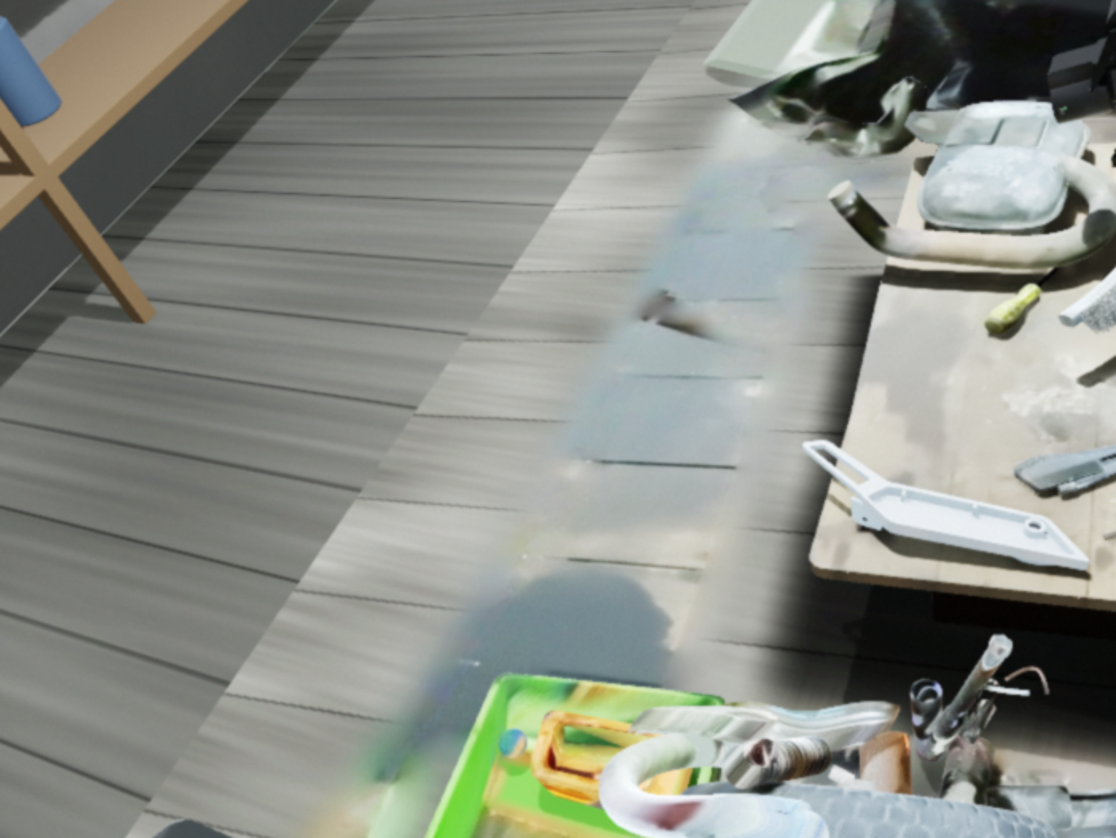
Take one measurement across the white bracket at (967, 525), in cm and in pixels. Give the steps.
Real size ≈ 26.6 cm
Edges: (840, 481), (1087, 567)
Size in pixels = √((1087 - 840)² + (567 - 481)²) = 262 px
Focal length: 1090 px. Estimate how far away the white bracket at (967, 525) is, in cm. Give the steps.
Depth = focal length · real size / size in pixels = 1090 · 26.6 / 262 = 110.7 cm
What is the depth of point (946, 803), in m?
0.92
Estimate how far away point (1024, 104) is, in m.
1.51
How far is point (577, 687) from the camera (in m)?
1.36
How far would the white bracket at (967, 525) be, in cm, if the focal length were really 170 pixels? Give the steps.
Depth = focal length · real size / size in pixels = 170 · 26.6 / 262 = 17.3 cm
